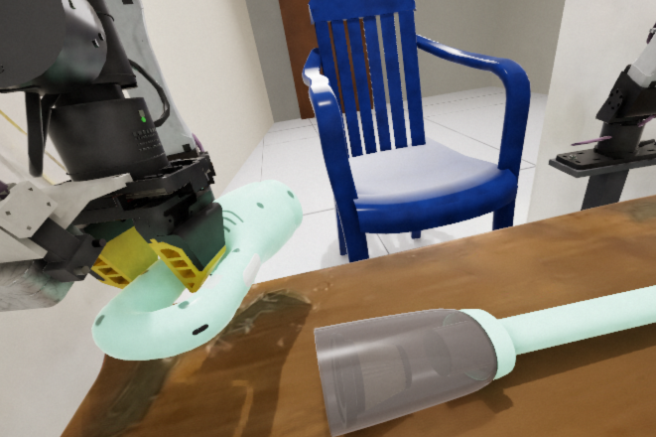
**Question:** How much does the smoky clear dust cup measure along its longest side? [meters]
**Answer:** 0.15 m

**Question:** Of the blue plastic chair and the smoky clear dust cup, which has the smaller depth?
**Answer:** the smoky clear dust cup

